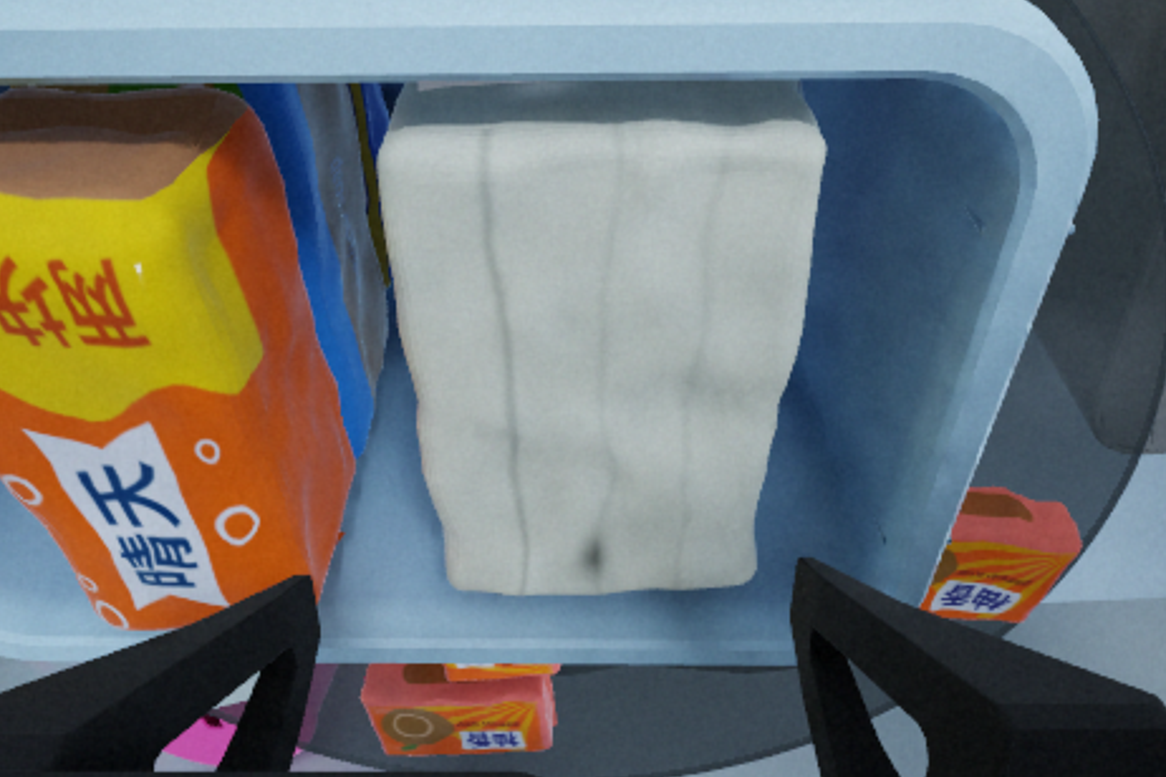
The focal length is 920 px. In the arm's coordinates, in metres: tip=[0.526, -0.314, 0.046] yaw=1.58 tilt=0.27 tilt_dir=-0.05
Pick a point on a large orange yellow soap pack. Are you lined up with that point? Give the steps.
Large orange yellow soap pack: pixel (157, 273)
Spot straight below the gripper: (563, 410)
Gap right in the image ≈ -0.073 m
Gap up in the image ≈ 0.045 m
Image right, in the arm's axes = (cos(yaw), sin(yaw)) = (cos(1.58), sin(1.58)) = (-0.009, 1.000)
Image up, in the arm's axes = (-sin(yaw), cos(yaw)) = (-1.000, -0.009)
Move = gap right × image right + gap up × image up = -0.073 × (-0.009, 1.000) + 0.045 × (-1.000, -0.009) = (-0.044, -0.073) m
Goal = tip + move = (0.526, -0.314) + (-0.044, -0.073) = (0.482, -0.387) m
Length of the move = √((-0.044)² + (-0.073)²) = 0.085 m
Lined up (within 0.02 m)? 0.085 ≥ 0.02, so no
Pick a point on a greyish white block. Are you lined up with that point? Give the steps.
Greyish white block: pixel (662, 324)
Spot straight below the gripper: (563, 410)
Gap right in the image ≈ 0.021 m
Gap up in the image ≈ 0.023 m
Image right, in the arm's axes = (cos(yaw), sin(yaw)) = (cos(1.58), sin(1.58)) = (-0.009, 1.000)
Image up, in the arm's axes = (-sin(yaw), cos(yaw)) = (-1.000, -0.009)
Move = gap right × image right + gap up × image up = 0.021 × (-0.009, 1.000) + 0.023 × (-1.000, -0.009) = (-0.023, 0.021) m
Goal = tip + move = (0.526, -0.314) + (-0.023, 0.021) = (0.503, -0.293) m
Length of the move = √((-0.023)² + 0.021²) = 0.031 m
Lined up (within 0.02 m)? 0.031 ≥ 0.02, so no
